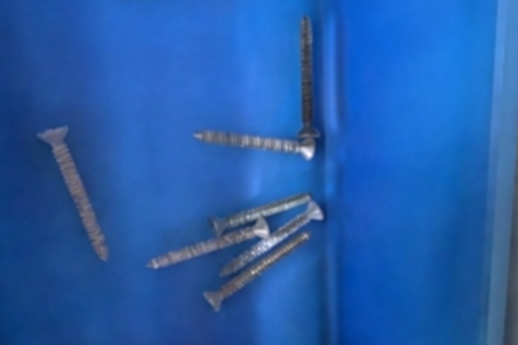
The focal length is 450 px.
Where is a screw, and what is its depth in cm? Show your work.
Location: (258, 141)
Edges: (204, 141), (314, 148)
Span in the image = √((314 − 204)² + (148 − 141)²) = 110 px
Physical span ≈ 2.7 cm
Depth = focal length × physical span ÷ span in the image = 450 × 2.7 ÷ 110 = 11.0 cm
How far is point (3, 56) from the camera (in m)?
0.09
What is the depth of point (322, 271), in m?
0.12
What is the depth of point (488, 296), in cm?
7.7
